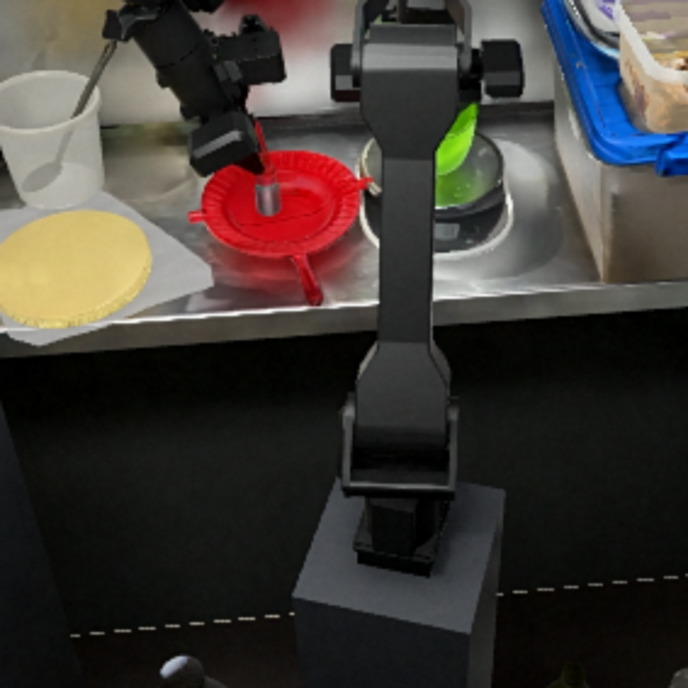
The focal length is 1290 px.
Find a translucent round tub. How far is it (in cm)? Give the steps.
Location: (57, 166)
Edges: (40, 70), (44, 208)
Size in the image = √((44 − 40)² + (208 − 70)²) = 138 px
Actual size ≈ 14.6 cm
Distance from the camera = focal length × actual size ÷ size in the image = 1290 × 14.6 ÷ 138 = 136.5 cm
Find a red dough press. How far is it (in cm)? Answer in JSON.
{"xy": [227, 202], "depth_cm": 131.4}
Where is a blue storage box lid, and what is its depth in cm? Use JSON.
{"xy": [584, 66], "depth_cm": 123.1}
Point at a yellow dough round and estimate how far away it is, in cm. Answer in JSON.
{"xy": [108, 246], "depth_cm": 128.0}
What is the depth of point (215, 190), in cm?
131.9
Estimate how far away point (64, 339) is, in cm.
122.4
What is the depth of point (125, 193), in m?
1.369
